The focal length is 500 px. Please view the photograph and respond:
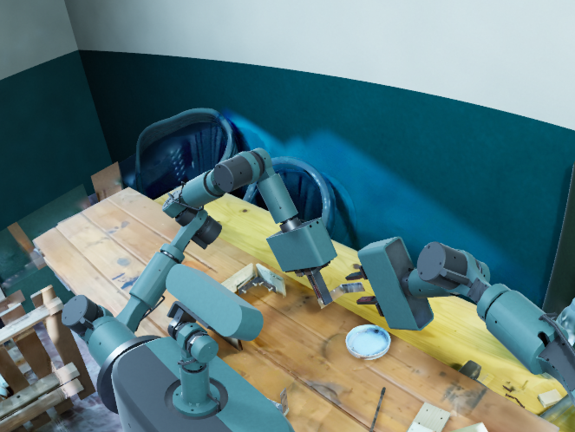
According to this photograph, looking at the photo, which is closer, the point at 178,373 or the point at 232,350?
the point at 178,373

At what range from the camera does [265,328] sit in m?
1.149

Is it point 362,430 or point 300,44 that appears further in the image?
point 300,44

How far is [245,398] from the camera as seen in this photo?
2.202 ft

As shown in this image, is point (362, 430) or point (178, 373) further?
point (362, 430)

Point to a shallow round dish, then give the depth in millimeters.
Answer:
(360, 343), 1075 millimeters

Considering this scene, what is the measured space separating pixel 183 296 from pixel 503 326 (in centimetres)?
39.6

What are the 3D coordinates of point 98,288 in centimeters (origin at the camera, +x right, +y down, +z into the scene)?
(-53.7, 20.7, 134.3)

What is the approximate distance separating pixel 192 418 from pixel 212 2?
208.8 cm

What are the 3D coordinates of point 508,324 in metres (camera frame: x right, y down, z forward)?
(0.251, 0.117, 0.516)

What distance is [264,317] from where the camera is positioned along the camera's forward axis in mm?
1183

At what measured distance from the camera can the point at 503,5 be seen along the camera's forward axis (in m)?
1.299

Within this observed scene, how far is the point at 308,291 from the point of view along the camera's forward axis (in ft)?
4.096

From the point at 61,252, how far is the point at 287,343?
0.884m

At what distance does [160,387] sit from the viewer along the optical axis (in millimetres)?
678

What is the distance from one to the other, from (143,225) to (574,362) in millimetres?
1411

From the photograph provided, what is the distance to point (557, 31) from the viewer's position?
47.86 inches

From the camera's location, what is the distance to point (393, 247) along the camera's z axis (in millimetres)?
784
